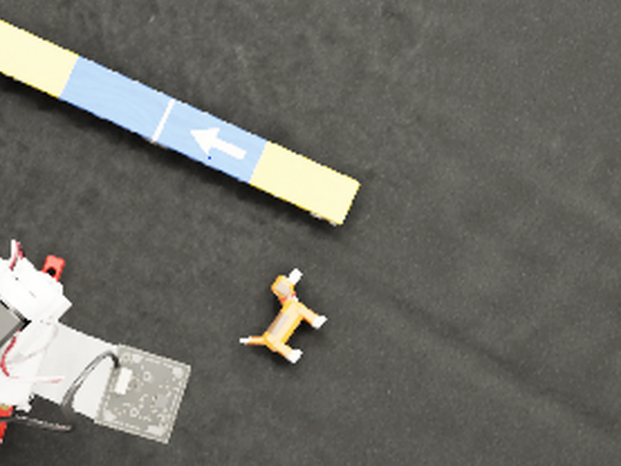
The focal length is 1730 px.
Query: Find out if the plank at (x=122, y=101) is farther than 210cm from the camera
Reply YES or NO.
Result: NO
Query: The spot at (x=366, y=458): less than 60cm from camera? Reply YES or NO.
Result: NO
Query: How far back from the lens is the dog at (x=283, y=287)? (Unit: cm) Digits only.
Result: 97
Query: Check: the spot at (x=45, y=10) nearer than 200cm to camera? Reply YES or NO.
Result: YES
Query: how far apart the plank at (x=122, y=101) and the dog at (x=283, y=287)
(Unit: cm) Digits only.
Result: 14
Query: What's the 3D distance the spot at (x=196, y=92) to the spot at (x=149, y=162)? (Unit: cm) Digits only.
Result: 5
